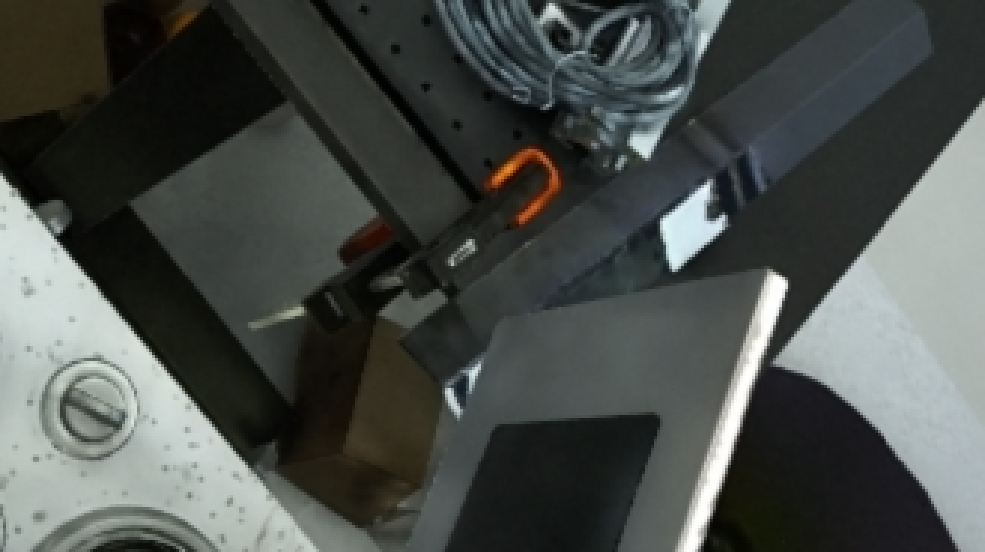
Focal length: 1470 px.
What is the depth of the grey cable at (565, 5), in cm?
77.0
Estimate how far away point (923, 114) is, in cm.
90.7
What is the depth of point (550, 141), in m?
0.771
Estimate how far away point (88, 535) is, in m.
0.769
